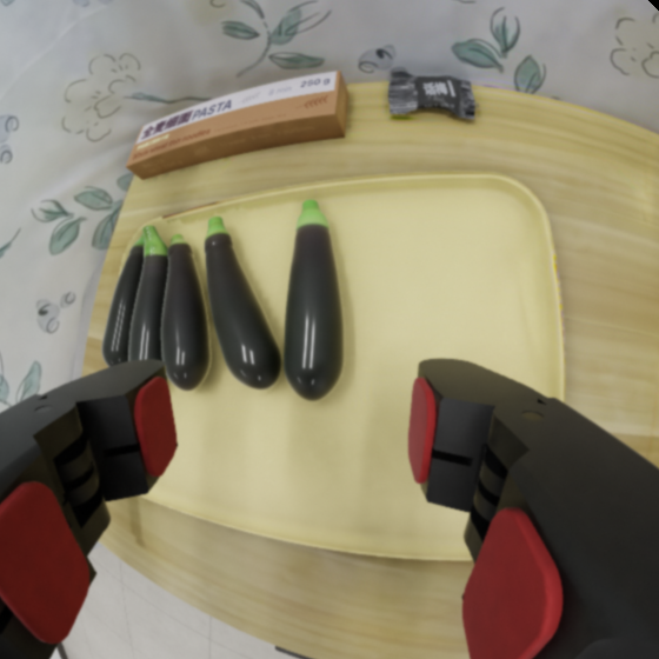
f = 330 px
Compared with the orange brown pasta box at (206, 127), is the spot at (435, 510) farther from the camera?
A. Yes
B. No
B
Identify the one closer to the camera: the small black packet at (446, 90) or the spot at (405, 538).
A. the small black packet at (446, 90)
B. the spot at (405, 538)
B
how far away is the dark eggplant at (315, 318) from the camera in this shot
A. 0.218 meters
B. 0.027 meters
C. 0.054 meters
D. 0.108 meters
A
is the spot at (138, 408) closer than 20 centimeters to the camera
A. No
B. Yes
B
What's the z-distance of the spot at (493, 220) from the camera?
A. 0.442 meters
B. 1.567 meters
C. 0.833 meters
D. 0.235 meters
D
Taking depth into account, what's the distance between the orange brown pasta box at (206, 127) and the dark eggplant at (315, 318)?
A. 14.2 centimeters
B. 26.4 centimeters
B
